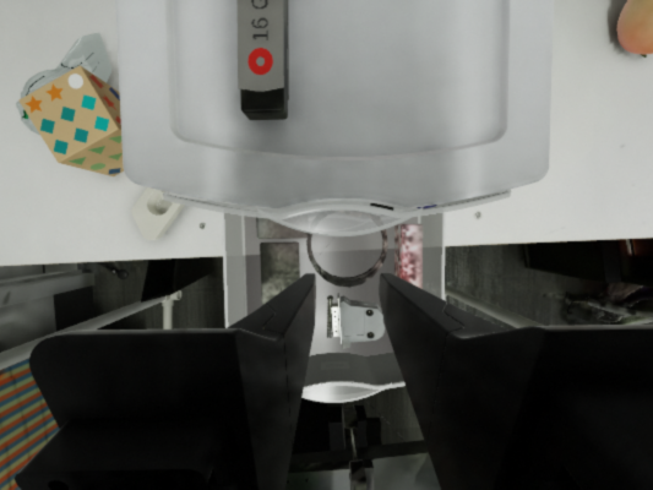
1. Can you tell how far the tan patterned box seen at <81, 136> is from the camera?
217 mm
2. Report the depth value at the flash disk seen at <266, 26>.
96 mm
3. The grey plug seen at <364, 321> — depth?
205 mm
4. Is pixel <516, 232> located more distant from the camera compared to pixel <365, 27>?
yes
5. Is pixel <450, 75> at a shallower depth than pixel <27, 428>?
yes
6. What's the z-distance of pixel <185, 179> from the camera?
107 mm
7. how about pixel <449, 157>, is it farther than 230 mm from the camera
no
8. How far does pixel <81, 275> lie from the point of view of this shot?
1058 mm
